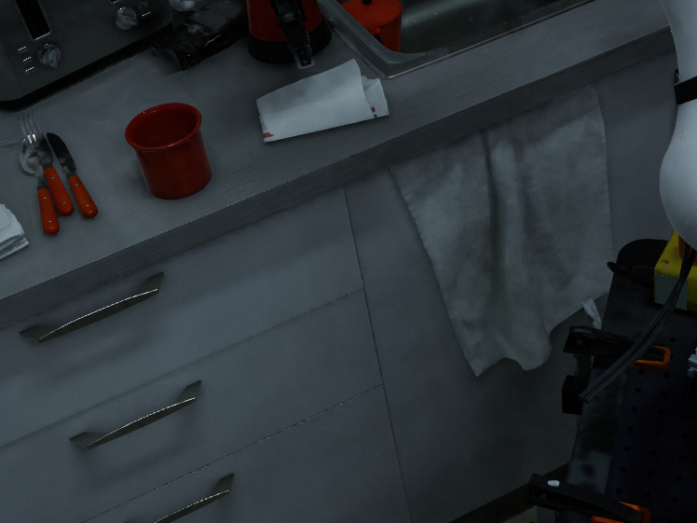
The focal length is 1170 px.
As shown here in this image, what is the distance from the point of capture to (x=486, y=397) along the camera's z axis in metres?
1.813

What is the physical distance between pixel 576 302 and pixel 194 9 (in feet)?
2.349

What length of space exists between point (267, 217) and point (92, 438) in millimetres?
363

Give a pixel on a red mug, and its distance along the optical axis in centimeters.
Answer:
(164, 139), 140.8 centimeters

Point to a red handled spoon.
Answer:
(26,162)

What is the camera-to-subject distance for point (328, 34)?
5.195 feet

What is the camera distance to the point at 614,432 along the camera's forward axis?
1.163 m

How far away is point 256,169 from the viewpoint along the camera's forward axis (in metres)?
1.397

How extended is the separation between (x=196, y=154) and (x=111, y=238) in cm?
13.7

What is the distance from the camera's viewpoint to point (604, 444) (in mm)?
1154

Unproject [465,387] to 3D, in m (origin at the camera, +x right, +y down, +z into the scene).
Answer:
(0.178, 0.192, 1.776)

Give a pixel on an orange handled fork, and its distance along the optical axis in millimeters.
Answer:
(69, 208), 1379 millimeters

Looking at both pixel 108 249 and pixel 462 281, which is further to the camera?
pixel 462 281

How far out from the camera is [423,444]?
1.811 metres

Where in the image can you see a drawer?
(34, 486)

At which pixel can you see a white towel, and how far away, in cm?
(318, 109), 144.8 cm

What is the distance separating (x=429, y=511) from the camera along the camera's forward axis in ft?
6.290

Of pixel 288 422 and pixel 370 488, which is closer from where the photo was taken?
pixel 288 422

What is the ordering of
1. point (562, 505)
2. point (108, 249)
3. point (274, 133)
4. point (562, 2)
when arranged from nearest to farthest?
point (562, 505) → point (108, 249) → point (274, 133) → point (562, 2)

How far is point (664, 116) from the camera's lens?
1.629 metres

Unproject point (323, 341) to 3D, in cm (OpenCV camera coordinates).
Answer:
(-3.4, 10.9, 158.9)

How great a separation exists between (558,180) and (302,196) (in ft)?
1.278
